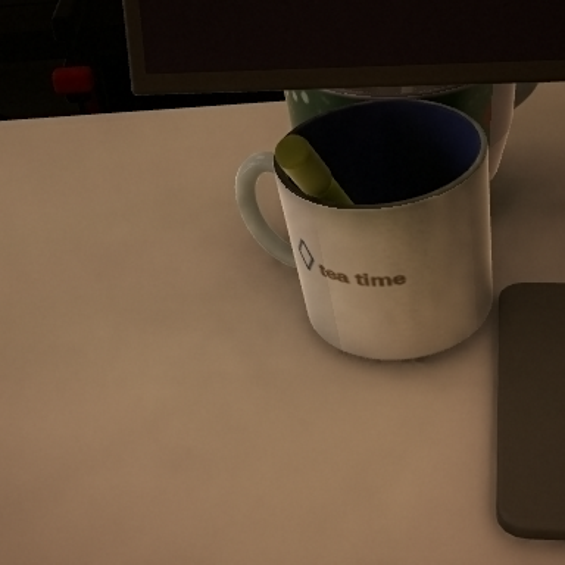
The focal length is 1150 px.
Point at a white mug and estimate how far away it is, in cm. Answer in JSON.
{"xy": [433, 218], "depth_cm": 51.6}
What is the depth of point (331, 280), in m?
0.542
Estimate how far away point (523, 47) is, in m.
0.377
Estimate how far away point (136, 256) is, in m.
0.659
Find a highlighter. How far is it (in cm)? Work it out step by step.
Location: (308, 177)
Edges: (298, 186), (326, 164)
Size in pixels = sqrt((326 - 298)^2 + (186 - 164)^2) = 36 px
Actual size ≈ 1.5 cm
Distance from the camera = focal length * actual size / size in pixels = 1150 * 1.5 / 36 = 47.9 cm
